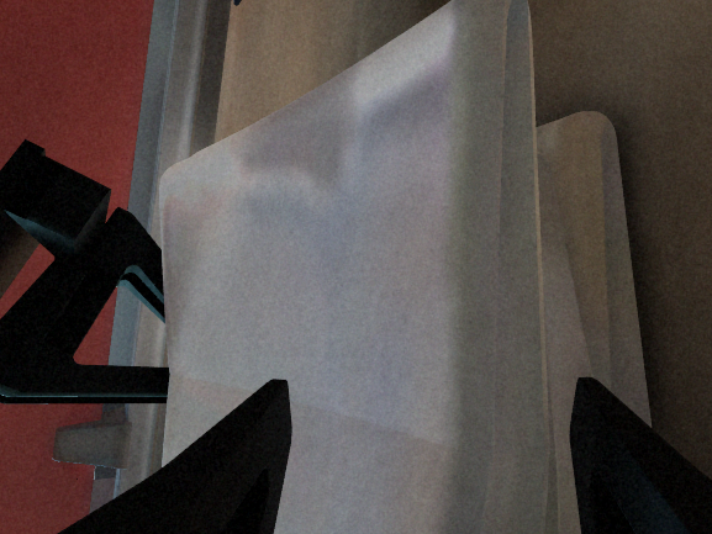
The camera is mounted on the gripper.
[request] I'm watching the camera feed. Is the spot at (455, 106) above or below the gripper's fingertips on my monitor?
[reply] Above.
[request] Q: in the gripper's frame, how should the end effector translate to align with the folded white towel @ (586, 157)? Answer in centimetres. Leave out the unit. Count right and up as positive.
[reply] [3.3, 3.4]
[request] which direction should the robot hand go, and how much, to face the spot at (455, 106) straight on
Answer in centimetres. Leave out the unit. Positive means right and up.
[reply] [0.4, 5.2]
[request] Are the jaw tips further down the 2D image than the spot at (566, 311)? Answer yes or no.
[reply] Yes.
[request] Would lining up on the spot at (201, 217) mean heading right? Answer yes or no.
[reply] No.
